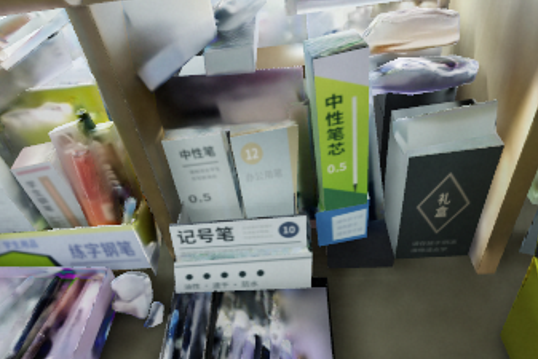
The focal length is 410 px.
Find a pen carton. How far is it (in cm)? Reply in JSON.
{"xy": [273, 179], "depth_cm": 41.8}
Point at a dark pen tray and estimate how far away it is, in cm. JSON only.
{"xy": [296, 316], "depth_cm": 42.0}
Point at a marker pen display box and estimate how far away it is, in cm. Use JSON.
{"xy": [200, 318], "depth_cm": 43.5}
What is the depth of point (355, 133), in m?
0.37
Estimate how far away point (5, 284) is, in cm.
49.2
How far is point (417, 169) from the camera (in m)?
0.38
